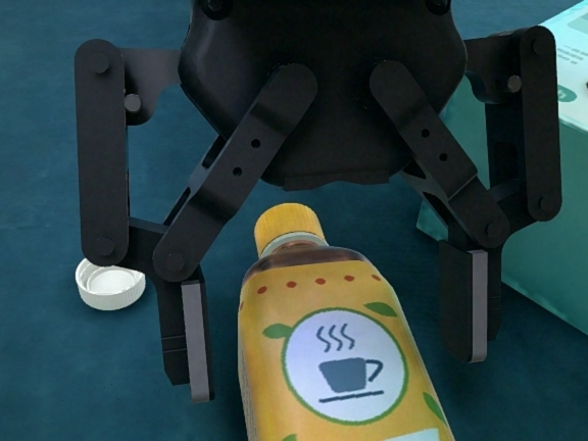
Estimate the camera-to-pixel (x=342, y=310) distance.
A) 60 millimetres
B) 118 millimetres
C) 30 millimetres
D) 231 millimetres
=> D) 231 millimetres
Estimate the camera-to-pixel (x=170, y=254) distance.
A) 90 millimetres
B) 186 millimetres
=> B) 186 millimetres
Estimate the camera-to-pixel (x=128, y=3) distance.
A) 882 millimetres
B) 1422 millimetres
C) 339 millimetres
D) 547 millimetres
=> D) 547 millimetres
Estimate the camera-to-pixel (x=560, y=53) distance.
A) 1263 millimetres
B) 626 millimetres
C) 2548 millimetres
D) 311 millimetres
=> D) 311 millimetres
